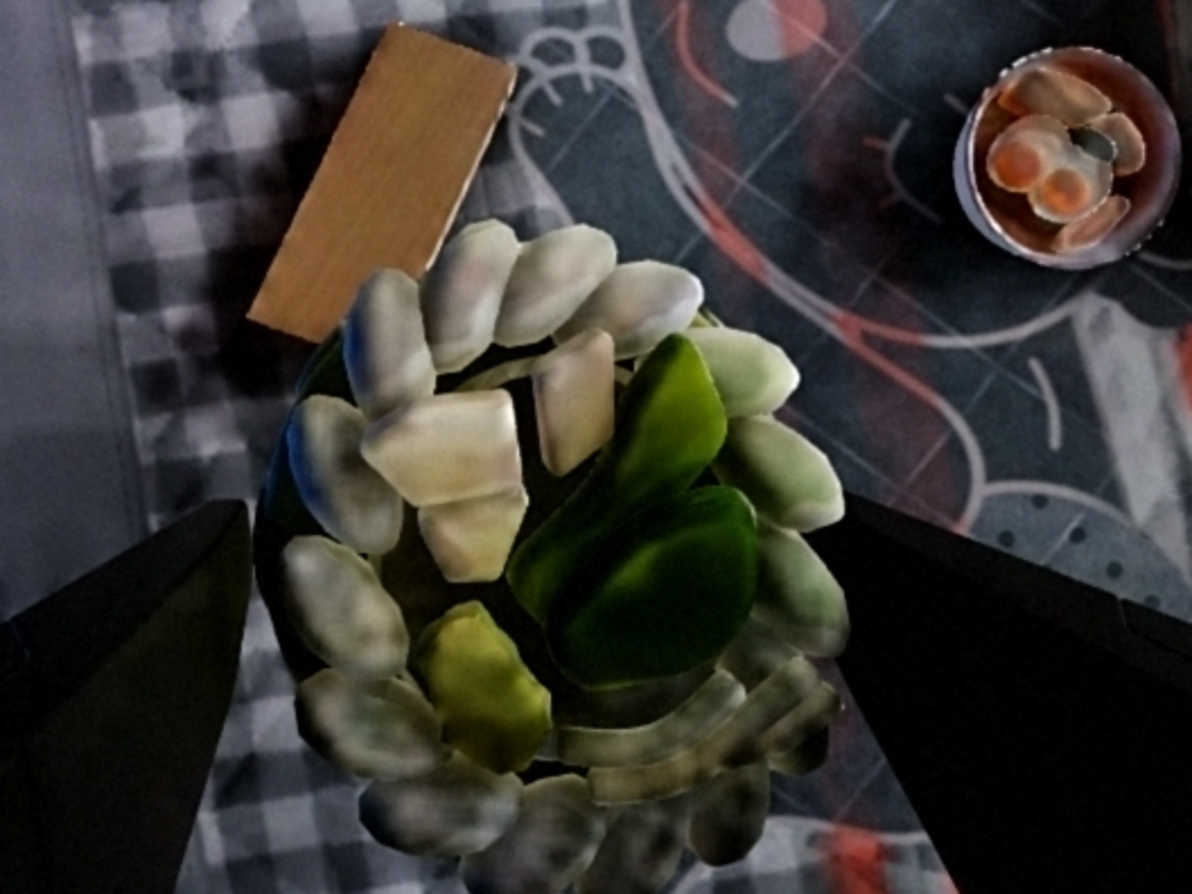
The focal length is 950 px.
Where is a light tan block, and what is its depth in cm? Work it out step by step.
Position in the image: (441, 111)
Opposite edges: (313, 343), (457, 45)
Apparent size = √((457 - 313)² + (343 - 45)²) = 331 px
Actual size ≈ 6.4 cm
Distance from the camera = focal length × actual size / apparent size = 950 × 6.4 / 331 = 18.4 cm
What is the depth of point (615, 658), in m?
0.088
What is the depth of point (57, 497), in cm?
19.5
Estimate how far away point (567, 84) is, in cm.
19.9
